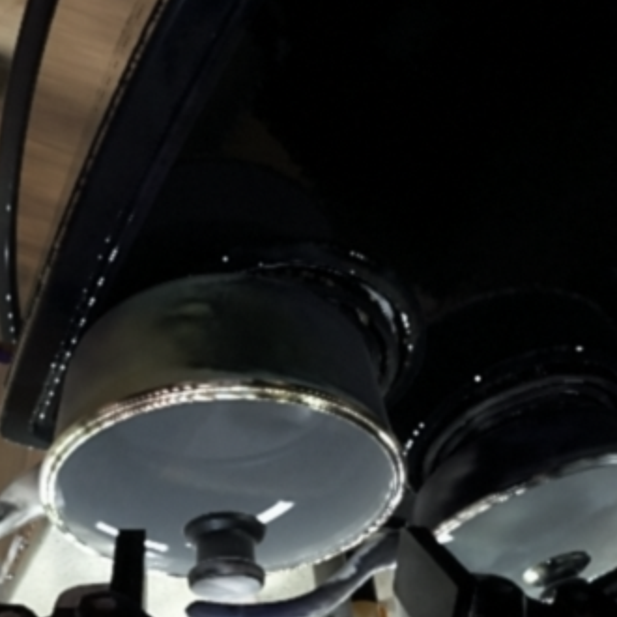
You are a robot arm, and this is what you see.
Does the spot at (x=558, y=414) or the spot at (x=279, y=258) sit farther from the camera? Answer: spot at (x=558, y=414)
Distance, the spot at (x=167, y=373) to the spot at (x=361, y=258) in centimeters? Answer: 13.2
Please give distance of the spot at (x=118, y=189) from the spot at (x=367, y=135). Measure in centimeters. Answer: 11.9
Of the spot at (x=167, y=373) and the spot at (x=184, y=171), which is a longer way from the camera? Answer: spot at (x=184, y=171)
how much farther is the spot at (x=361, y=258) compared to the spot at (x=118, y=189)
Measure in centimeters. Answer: 5.5
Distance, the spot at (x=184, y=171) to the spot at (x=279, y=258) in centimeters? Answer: 7.0
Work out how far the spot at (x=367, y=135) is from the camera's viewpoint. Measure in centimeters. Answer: 28.1
